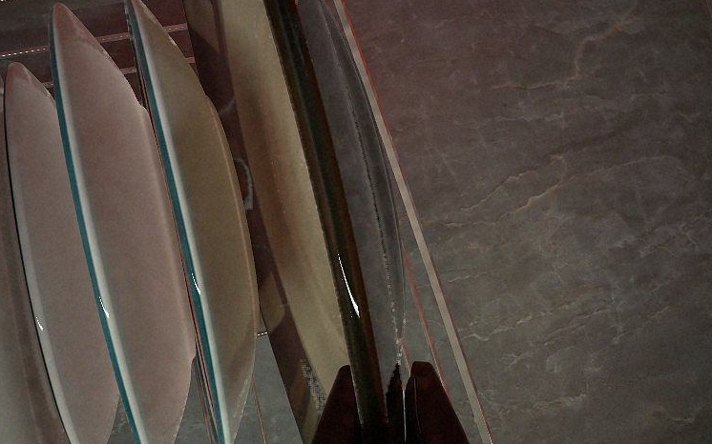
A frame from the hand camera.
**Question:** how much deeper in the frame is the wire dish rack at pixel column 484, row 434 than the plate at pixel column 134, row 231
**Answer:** about 83 millimetres

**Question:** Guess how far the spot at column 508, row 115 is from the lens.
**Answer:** about 397 millimetres

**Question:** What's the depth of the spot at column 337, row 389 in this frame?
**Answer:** about 91 millimetres

